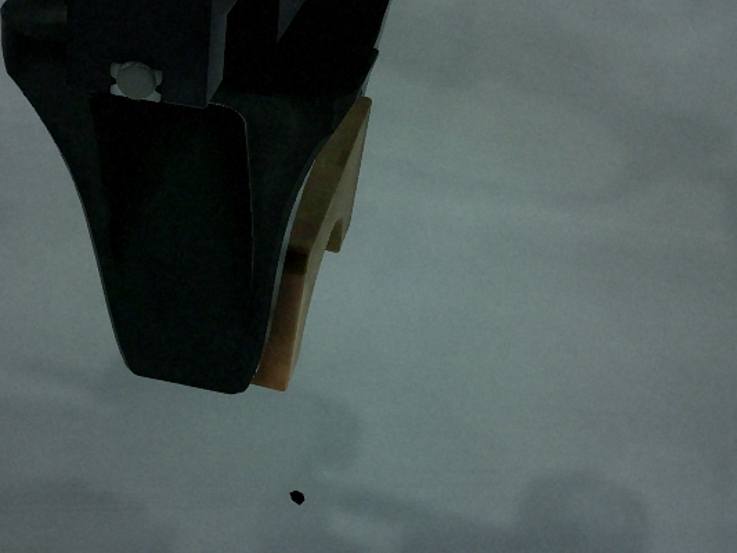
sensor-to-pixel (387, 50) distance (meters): 0.59
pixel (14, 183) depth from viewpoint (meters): 0.49
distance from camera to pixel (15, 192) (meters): 0.49
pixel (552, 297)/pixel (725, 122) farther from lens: pixel (725, 122)
